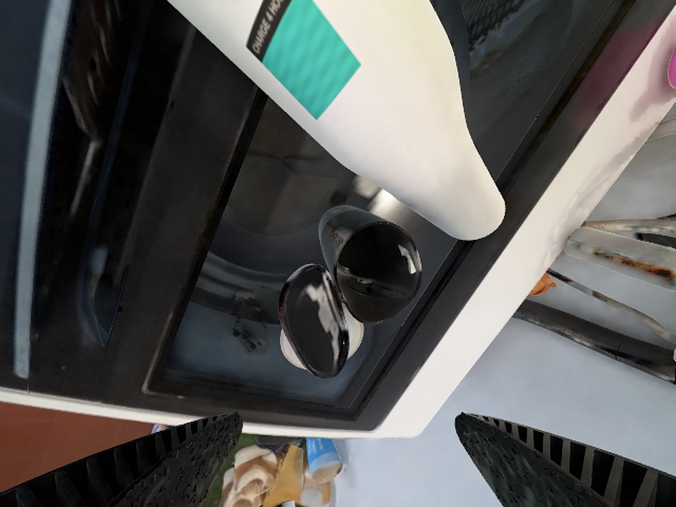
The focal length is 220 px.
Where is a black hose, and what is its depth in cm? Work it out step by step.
Location: (594, 335)
Edges: (593, 350), (603, 326)
Span in the image = sqrt((603 - 593)^2 + (350 - 326)^2) = 26 px
Real span ≈ 3.8 cm
Distance from the camera = focal length * real span / span in the image = 220 * 3.8 / 26 = 32.2 cm
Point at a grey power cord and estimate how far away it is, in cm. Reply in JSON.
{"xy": [654, 326], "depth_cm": 23.6}
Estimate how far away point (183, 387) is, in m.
0.197
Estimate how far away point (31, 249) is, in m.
0.137
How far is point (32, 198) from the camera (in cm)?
12.9
